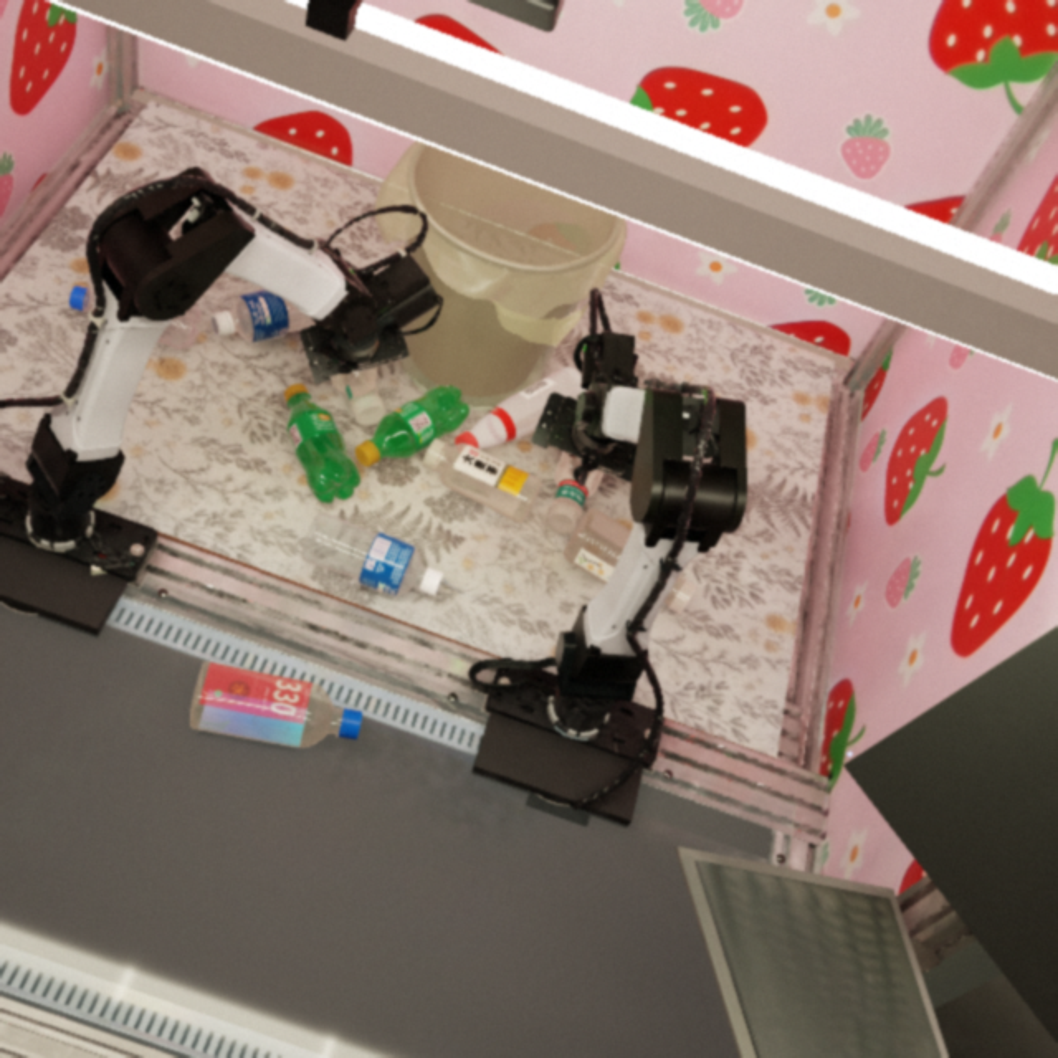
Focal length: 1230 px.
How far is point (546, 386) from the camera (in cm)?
162.3
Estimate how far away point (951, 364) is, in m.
1.546
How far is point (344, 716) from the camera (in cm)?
128.3
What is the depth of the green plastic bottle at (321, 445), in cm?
148.1
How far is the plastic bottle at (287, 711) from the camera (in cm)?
124.6
